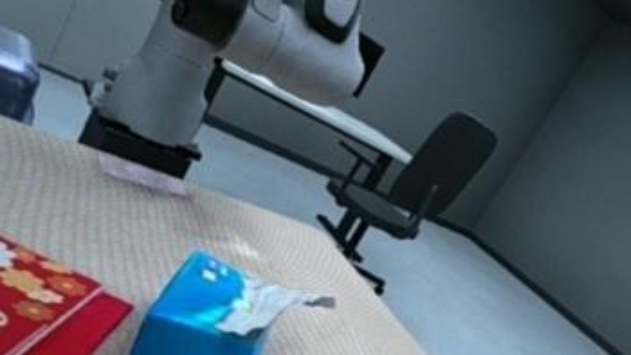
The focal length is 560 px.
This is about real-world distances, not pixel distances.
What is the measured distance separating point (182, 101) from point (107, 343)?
0.599 m

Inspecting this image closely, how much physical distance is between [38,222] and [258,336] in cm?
26.2

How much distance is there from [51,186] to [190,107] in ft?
1.249

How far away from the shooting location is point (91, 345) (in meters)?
0.425

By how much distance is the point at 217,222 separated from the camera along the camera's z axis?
2.620ft

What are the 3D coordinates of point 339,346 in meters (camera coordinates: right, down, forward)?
(0.029, 0.195, 0.624)

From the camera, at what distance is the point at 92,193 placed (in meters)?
0.688

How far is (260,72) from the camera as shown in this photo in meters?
0.688

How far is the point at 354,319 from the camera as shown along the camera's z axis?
0.716m

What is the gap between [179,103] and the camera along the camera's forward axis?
0.985m

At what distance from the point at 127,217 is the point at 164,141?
13.07 inches

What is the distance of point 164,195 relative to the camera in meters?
0.796

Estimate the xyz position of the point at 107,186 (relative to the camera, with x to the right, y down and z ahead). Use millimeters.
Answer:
(-246, 16, 728)

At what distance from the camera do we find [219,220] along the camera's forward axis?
0.808 meters

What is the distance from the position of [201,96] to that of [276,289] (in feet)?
1.999

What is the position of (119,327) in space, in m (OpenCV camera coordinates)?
(-0.156, 0.124, 0.472)

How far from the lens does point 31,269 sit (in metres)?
0.468
